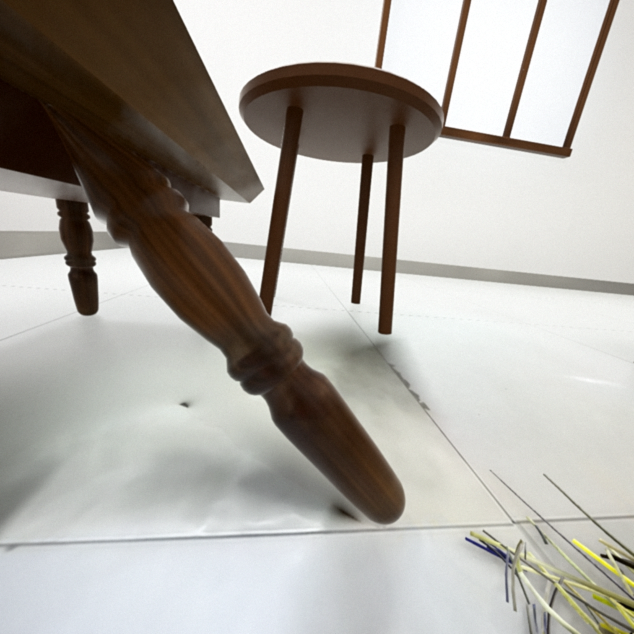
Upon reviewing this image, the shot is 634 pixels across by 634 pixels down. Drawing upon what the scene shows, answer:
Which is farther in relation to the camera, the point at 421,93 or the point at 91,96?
the point at 421,93

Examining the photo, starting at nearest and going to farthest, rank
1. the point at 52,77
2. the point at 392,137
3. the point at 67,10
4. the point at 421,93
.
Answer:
1. the point at 67,10
2. the point at 52,77
3. the point at 421,93
4. the point at 392,137

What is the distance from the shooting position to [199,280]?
0.488ft

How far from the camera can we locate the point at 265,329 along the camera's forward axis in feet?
0.542

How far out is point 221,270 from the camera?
15.5 centimetres

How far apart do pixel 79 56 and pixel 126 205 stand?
5.9cm

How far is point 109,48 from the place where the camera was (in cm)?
10.4

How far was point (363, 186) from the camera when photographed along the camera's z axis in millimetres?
739

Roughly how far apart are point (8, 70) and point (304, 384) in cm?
19.9

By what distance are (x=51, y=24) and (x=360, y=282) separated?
0.790 metres

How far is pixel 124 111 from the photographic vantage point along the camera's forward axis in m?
0.141

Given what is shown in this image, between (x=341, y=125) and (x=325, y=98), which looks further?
(x=341, y=125)

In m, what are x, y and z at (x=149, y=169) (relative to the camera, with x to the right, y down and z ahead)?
(-0.097, -0.085, 0.153)

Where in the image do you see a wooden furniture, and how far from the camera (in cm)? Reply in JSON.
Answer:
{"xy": [328, 425], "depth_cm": 16.7}

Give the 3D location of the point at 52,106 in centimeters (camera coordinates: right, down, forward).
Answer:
(-14.1, -11.3, 14.3)

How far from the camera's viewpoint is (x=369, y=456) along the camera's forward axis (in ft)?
0.588

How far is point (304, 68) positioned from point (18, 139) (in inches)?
16.60

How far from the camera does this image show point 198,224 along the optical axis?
0.160 metres
